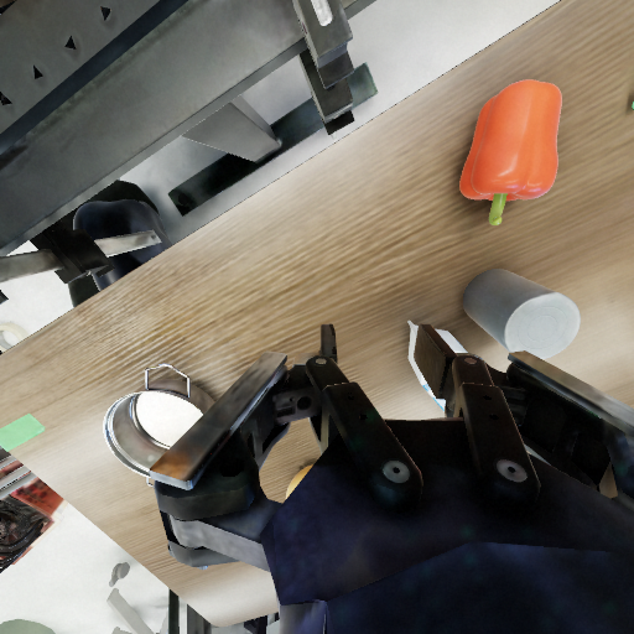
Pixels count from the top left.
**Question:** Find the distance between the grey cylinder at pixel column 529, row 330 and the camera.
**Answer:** The grey cylinder at pixel column 529, row 330 sits about 7 in away.

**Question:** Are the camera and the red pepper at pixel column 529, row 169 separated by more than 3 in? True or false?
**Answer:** true

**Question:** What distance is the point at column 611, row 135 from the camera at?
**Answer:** Estimated at 8 in.

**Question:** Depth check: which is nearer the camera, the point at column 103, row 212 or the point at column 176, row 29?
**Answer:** The point at column 176, row 29 is closer.

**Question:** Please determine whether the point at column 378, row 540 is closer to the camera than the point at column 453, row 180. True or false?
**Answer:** true

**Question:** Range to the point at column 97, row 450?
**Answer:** 12 in.

